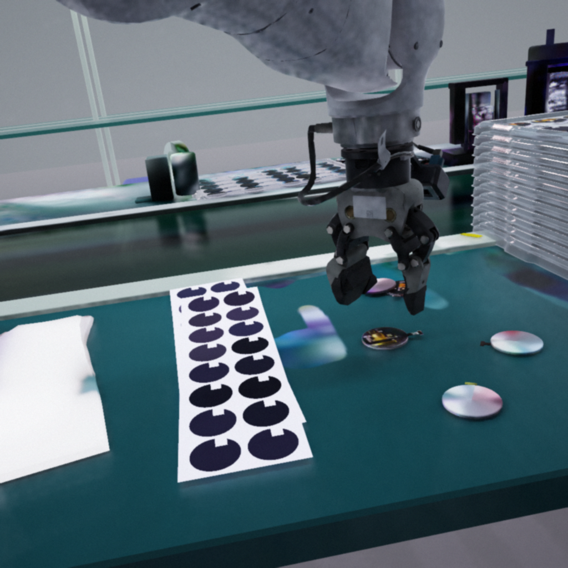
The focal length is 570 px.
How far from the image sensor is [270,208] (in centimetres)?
117.1

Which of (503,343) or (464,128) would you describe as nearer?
(503,343)

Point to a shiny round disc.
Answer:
[525, 341]

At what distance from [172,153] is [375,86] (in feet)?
3.438

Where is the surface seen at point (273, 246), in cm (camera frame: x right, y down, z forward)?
(-1.7, -6.1, 92.3)

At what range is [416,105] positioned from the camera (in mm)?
466

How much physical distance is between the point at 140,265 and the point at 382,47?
1.972ft

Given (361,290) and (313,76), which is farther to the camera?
(361,290)

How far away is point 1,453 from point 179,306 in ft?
0.954

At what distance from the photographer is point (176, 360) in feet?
1.876

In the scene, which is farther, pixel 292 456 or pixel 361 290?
pixel 361 290

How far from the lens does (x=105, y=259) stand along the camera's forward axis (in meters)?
0.949

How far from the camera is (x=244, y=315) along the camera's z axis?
655mm

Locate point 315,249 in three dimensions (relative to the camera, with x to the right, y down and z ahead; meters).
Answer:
(0.049, -0.054, 0.883)

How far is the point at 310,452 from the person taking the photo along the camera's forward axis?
1.352ft

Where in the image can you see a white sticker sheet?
(233, 363)

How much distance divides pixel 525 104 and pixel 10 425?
1.362m

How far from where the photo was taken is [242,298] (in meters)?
0.698

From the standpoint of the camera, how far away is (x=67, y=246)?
105.3 centimetres
